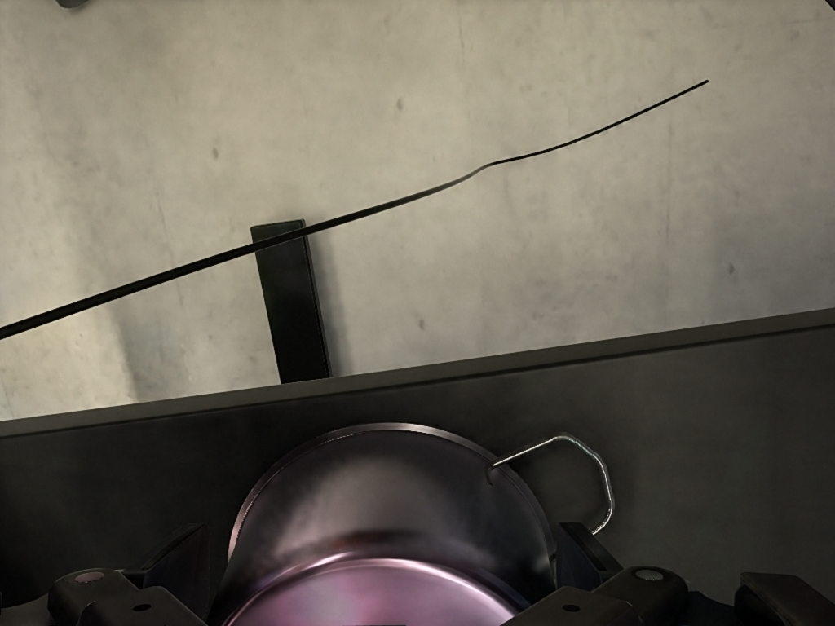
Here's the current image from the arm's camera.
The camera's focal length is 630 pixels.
Where does the spot at pixel (704, 514) sit relative to the end effector, in its frame, along all three axes?

Right by 9.1 cm, up by 0.5 cm, forward by 1.2 cm

How far ahead, along the approach direction, is the spot at pixel (117, 484) from the gripper fingers?

Around 1.0 cm

Compared with the jaws, is the spot at pixel (117, 484) on the left or the right?

Left

For the gripper to line up with the spot at pixel (216, 448), what vertical move in the end effector's frame is needed?

Up by 2.5 cm

The spot at pixel (216, 448) — how far ahead of the fingertips along the approach axis?

Around 0.7 cm

